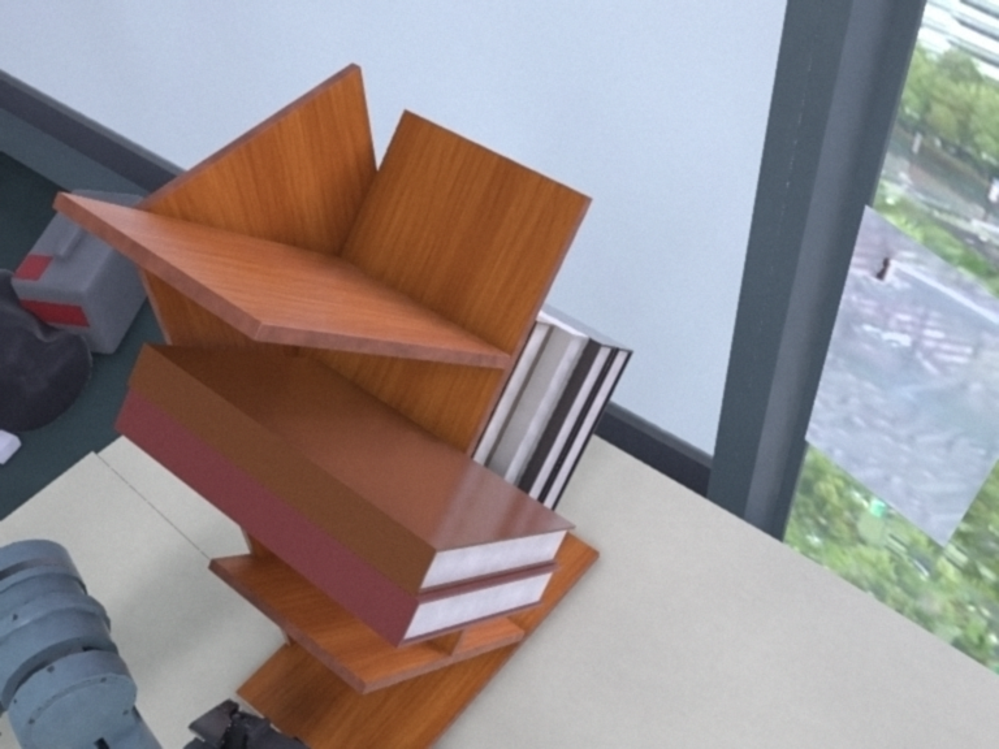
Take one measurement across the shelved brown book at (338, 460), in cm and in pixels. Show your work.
Actual size ≈ 24.3 cm
Opposite edges: (157, 343), (513, 573)
Size in the image = √((513 − 157)² + (573 − 343)²) = 424 px
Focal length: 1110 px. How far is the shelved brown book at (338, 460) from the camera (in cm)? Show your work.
Distance = focal length × actual size / size in the image = 1110 × 24.3 / 424 = 63.6 cm
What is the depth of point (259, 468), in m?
0.590
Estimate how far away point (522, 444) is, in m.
0.757
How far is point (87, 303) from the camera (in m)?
2.232
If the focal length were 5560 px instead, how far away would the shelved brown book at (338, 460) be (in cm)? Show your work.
Distance = focal length × actual size / size in the image = 5560 × 24.3 / 424 = 318.7 cm
